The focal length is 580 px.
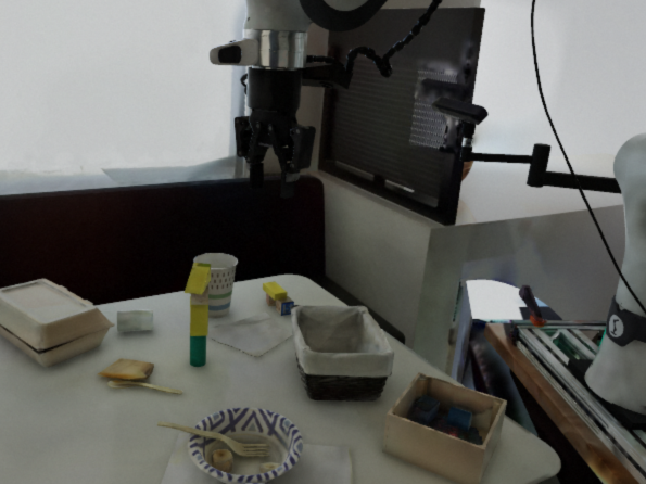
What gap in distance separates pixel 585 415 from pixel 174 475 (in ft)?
2.014

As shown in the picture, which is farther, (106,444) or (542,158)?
(542,158)

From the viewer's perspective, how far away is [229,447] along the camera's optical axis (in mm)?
778

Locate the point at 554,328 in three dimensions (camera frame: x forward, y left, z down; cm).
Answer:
(113.9, -43.7, 16.3)

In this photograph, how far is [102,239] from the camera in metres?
1.666

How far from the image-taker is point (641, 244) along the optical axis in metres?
0.850

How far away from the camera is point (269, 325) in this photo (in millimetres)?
1161

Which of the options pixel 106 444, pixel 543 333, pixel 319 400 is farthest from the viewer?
pixel 543 333

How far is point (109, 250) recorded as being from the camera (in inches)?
66.20

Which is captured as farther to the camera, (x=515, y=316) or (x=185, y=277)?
(x=185, y=277)

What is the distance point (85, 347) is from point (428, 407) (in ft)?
1.914

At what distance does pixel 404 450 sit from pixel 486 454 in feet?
0.352

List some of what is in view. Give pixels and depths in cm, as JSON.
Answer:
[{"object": "white napkin", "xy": [266, 329], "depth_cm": 114.1}, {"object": "yellow block", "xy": [194, 285], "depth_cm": 93.1}, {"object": "wooden box", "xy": [457, 469], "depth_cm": 78.2}, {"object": "lined basket", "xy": [357, 347], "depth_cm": 106.2}, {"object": "takeout box", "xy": [55, 335], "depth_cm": 93.7}]

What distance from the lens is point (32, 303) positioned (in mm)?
1004

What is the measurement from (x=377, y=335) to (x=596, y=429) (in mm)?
345

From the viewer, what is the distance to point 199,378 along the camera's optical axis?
3.165 feet

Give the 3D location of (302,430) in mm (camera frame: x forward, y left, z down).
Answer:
(862, 31, 276)

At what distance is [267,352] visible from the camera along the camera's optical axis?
3.491ft
